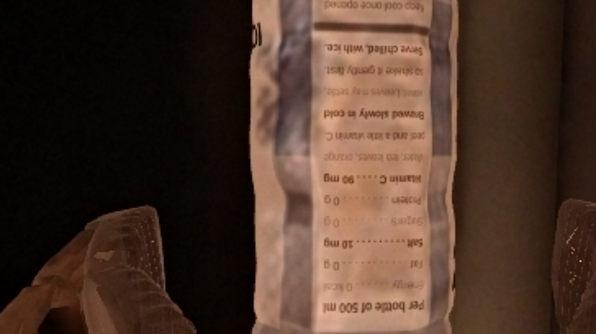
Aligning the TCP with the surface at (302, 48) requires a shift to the left.
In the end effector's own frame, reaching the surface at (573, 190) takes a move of 8 centimetres to the right, 1 centimetre down and 5 centimetres forward.
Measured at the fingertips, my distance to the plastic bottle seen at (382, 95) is 4 centimetres.
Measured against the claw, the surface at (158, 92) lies left.
